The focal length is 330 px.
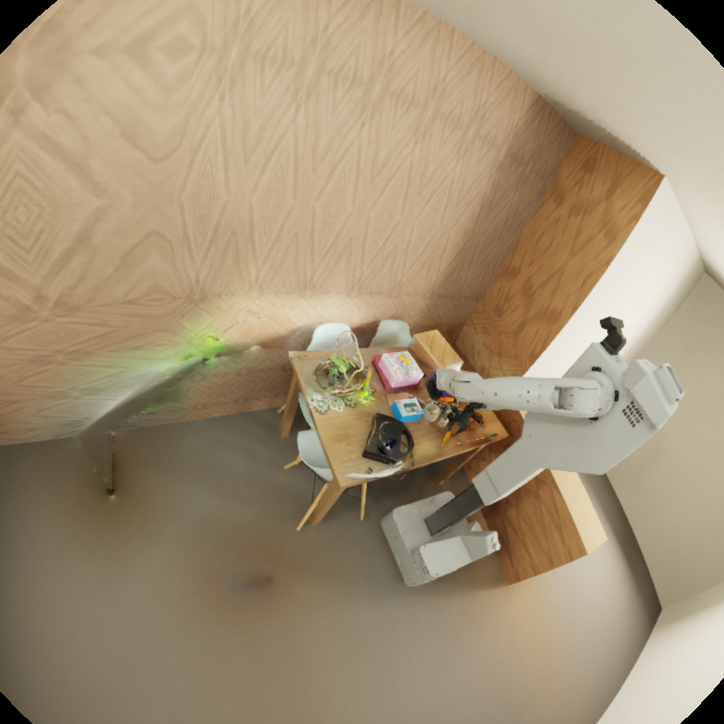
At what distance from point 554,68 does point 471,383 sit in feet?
4.549

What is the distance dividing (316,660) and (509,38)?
300.6 centimetres

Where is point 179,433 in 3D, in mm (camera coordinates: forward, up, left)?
(1927, -472, 1216)

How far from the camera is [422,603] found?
64.69 inches

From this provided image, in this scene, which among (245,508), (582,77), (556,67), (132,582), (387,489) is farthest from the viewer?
(387,489)

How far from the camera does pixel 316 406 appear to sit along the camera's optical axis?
1546mm

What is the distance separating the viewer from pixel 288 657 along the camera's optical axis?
1.201 metres

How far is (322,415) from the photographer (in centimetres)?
152.7

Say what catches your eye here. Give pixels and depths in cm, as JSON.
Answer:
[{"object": "lace doily", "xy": [334, 404], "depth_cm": 159.4}, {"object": "white lamp carton", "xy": [403, 406], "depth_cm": 165.7}, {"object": "black sandwich maker", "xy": [382, 440], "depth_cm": 143.8}, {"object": "brown cardboard box", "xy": [431, 347], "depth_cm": 200.6}]

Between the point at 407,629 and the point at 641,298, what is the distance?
2867mm

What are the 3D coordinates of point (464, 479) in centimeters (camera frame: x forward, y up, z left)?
(246.1, -94.7, -83.1)

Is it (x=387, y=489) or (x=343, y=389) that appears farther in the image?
(x=387, y=489)

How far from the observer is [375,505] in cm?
206.7

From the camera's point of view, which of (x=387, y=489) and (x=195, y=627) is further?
(x=387, y=489)

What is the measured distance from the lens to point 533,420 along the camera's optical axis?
1.169 m

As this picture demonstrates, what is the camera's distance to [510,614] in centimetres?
169.3

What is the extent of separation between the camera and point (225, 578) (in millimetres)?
1415

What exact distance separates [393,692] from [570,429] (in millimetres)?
1714
